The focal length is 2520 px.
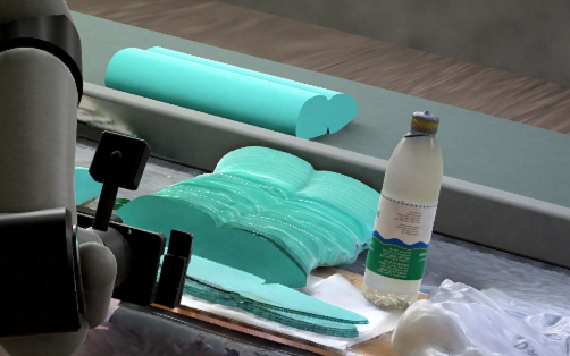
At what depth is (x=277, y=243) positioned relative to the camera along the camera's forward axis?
2.86 metres

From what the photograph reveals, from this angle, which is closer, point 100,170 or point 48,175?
point 48,175

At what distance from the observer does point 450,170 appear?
3552mm

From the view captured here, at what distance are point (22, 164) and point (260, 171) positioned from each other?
137.0 centimetres

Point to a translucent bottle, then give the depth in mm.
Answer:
[405,172], 2776 mm

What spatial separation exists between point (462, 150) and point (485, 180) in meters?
0.17

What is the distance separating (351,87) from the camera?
3.97m

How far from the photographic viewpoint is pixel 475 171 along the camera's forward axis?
357.0cm

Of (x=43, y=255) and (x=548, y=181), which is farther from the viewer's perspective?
(x=548, y=181)

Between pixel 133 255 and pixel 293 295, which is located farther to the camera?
pixel 293 295

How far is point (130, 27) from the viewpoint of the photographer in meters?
4.14

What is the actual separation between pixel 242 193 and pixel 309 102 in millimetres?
543

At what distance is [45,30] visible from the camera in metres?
1.90

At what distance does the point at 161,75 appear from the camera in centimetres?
359.9

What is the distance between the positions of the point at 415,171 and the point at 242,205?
0.27m

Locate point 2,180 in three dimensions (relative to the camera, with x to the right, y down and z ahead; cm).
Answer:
(-20.0, 0.2, 178.4)

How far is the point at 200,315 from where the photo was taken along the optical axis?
105.99 inches

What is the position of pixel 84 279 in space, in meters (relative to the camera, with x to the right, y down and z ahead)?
(-0.140, 0.071, 1.756)

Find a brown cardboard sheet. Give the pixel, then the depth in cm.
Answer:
(379, 348), 268.2 cm
